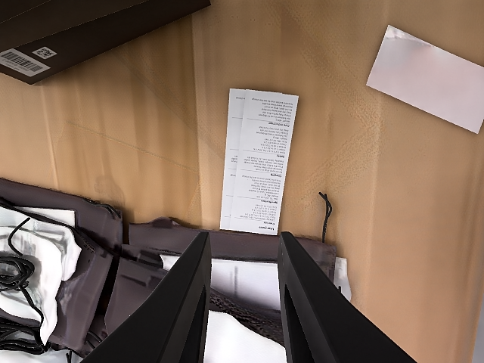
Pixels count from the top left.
> What does the white folded paper manual measure across in millimetres?
about 60 mm
> How much does the white folded paper manual measure along its longest side in millimetres?
about 134 mm
